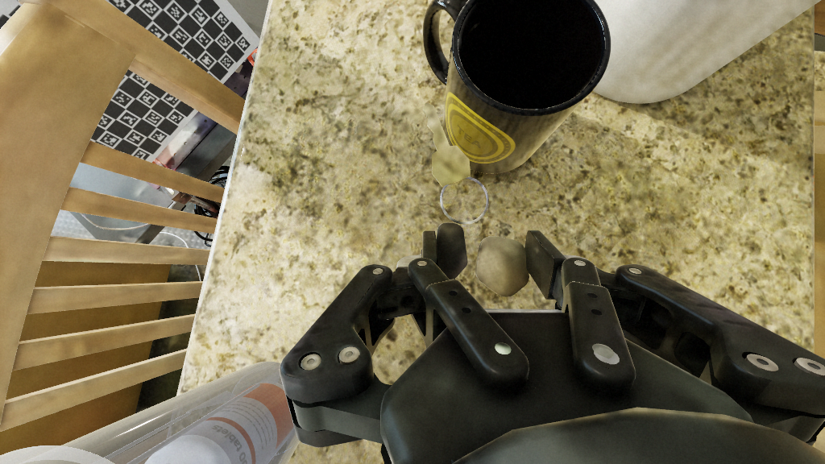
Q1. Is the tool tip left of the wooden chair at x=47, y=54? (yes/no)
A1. no

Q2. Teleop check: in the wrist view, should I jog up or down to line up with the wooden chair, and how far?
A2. up: 0.110 m

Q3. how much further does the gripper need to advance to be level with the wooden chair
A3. approx. 0.086 m

